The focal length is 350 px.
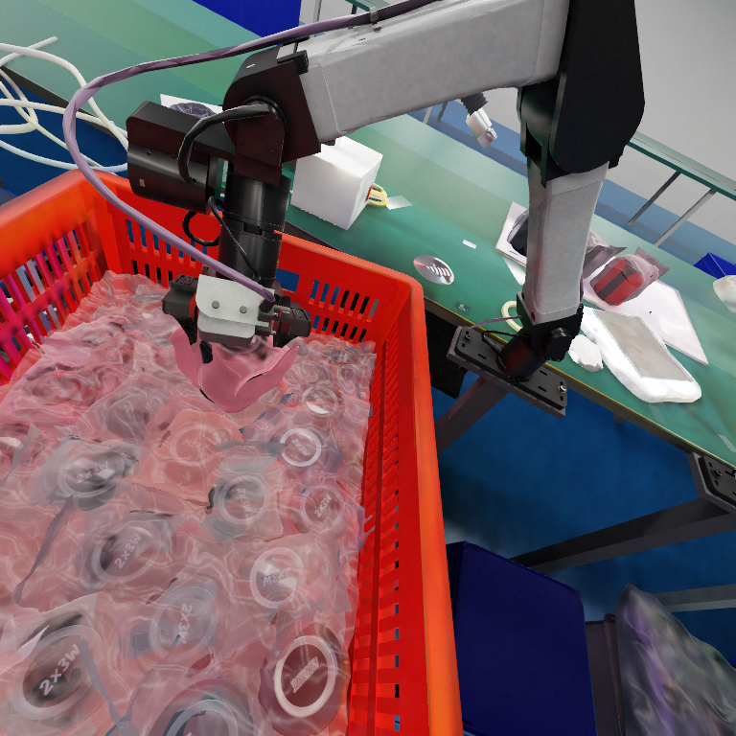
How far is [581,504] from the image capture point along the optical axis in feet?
4.701

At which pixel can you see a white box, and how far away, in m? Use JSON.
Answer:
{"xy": [346, 165], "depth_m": 0.652}

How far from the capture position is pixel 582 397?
1868 mm

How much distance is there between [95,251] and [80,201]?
0.070 metres

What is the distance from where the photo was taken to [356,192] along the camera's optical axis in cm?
66.2

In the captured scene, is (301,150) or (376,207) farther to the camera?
(376,207)

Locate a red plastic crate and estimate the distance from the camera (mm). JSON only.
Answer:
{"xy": [291, 664], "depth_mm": 307}

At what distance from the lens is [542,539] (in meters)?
1.283

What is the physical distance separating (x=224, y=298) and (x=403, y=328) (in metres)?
0.269

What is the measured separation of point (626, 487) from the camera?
1.570 metres

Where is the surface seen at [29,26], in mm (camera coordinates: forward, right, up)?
(837, -813, 820)

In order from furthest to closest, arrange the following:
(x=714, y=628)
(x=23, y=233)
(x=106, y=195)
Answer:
(x=714, y=628) → (x=23, y=233) → (x=106, y=195)

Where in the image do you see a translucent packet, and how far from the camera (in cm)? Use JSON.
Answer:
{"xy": [30, 713], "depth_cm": 24.4}

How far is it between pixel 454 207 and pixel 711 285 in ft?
3.474

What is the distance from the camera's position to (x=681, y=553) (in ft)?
4.728

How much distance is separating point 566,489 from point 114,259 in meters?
1.670

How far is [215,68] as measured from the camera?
1045 millimetres

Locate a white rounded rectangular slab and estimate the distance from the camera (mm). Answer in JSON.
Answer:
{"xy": [652, 364], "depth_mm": 729}

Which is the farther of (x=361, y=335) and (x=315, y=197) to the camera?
(x=361, y=335)

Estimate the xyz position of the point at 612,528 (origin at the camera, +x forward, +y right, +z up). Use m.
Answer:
(0.780, 0.548, -0.359)

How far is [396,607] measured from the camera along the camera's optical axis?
3.296 feet
